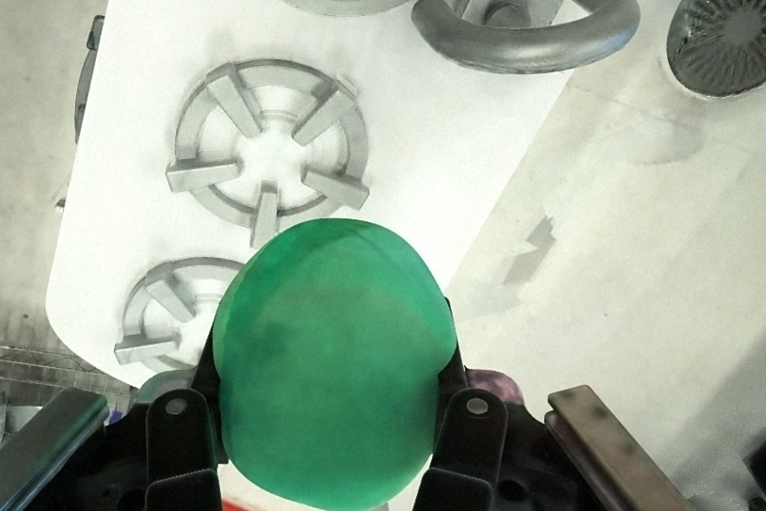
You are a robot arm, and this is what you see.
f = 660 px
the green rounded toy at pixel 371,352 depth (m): 0.135
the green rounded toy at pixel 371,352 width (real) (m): 0.050
